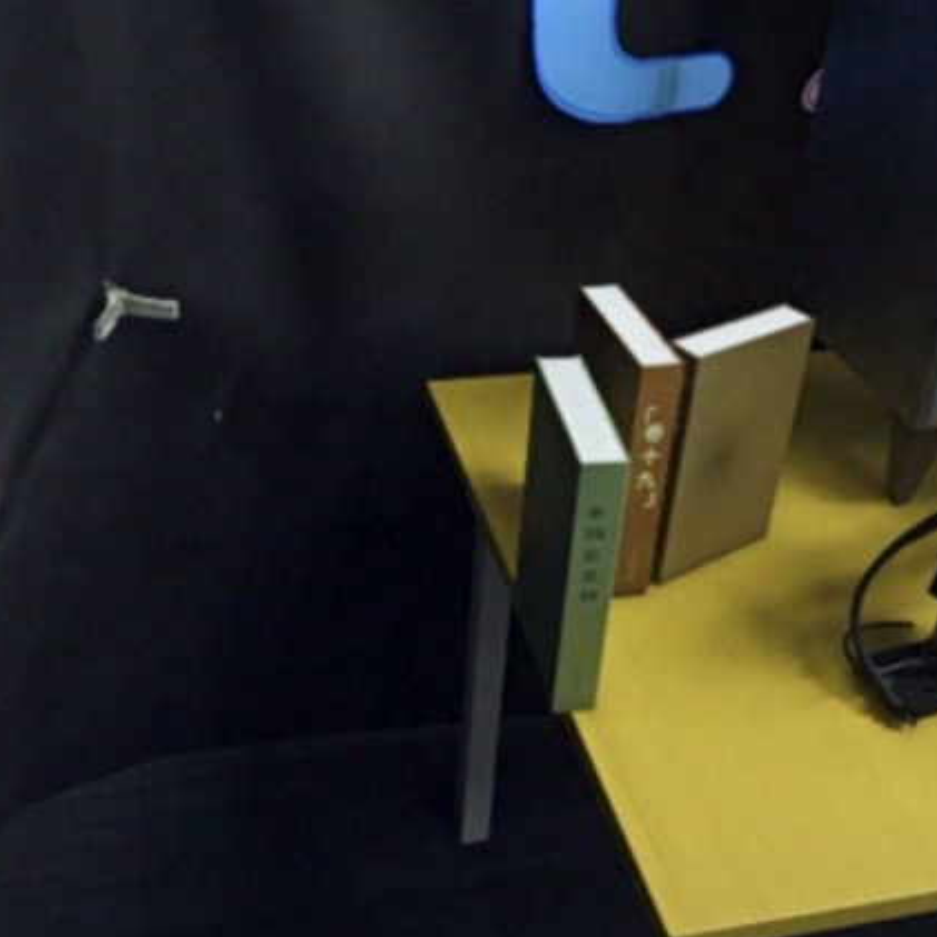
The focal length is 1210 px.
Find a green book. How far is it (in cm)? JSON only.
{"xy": [575, 421], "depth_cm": 99.8}
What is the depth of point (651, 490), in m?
1.153
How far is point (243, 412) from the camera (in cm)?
161.6
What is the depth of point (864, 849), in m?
0.954
